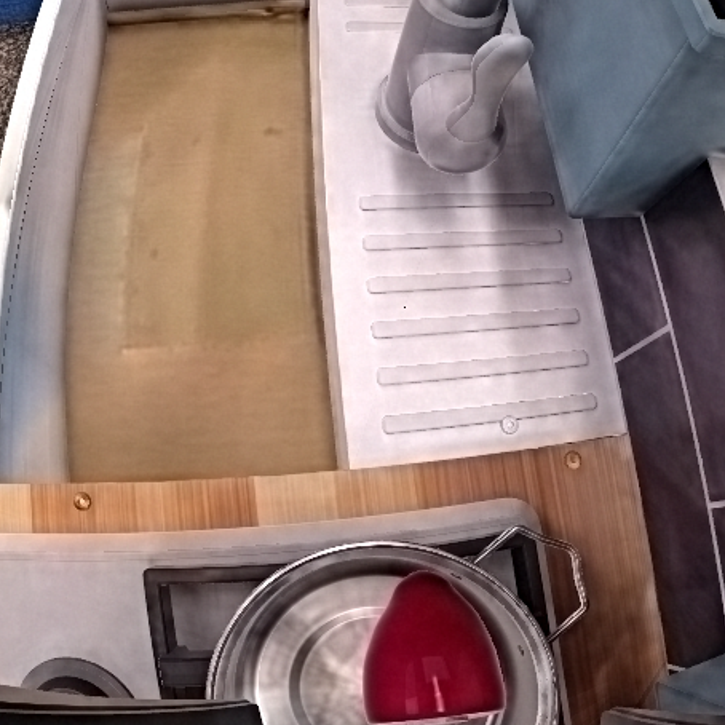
**Question:** Estimate how far from the lens the spot at (637,478) is.
**Answer:** ~24.3 cm

**Question:** Is the spot at (372,653) in front of the tap lever near (454,141), as seen from the camera? Return a boolean.
**Answer:** true

**Question:** Estimate how far the tap lever near (454,141) lies from the spot at (249,88) in the physical scene.
**Answer:** ~23.2 cm

**Question:** camera to the spot at (706,542) longer than camera to the spot at (249,88)? Return a boolean.
**Answer:** false

**Question:** The spot at (566,358) or the spot at (281,425), farther from camera?
**Answer:** the spot at (281,425)

**Question:** What's the range from the camera to the spot at (376,636)?
**Answer:** ~17.0 cm

